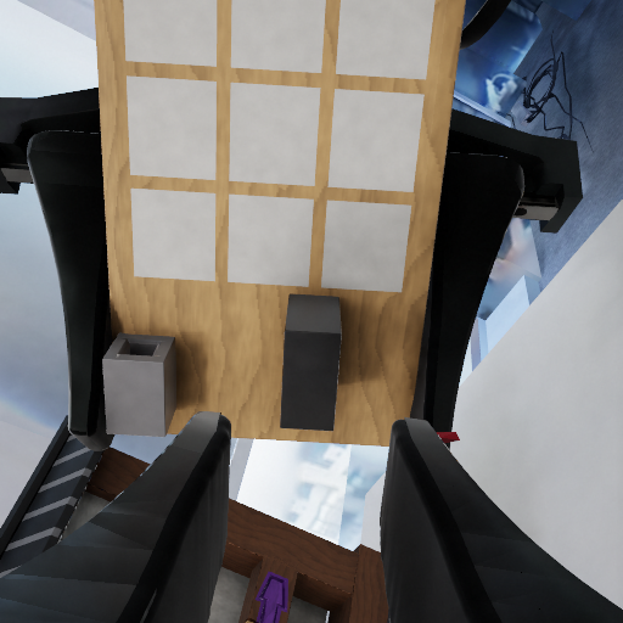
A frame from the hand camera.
Judge whether the spot at (268, 529) lies more than 86 centimetres away from the camera.
1: No 2: Yes
1
please estimate depth for the spot at (285, 369)
1: 25 centimetres 2: 15 centimetres 3: 10 centimetres
2
distance from camera to the spot at (476, 445)?
1: 70 centimetres 2: 40 centimetres
1
Find the depth of the spot at (374, 527).
1: 127 centimetres 2: 85 centimetres
2
Which is closer: the spot at (516, 554), the spot at (164, 424)?
1: the spot at (516, 554) 2: the spot at (164, 424)
1
